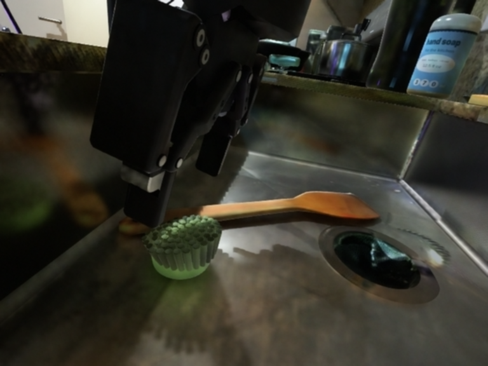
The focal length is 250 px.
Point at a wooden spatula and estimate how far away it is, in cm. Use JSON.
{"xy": [331, 200], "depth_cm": 35.2}
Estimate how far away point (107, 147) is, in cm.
9.7
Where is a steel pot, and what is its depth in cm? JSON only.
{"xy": [346, 54], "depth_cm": 93.6}
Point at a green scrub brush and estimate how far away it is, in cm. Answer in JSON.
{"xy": [171, 247], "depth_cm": 18.5}
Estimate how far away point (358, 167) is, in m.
0.494
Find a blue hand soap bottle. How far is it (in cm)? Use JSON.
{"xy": [456, 43], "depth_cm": 39.6}
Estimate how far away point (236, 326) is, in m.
0.174
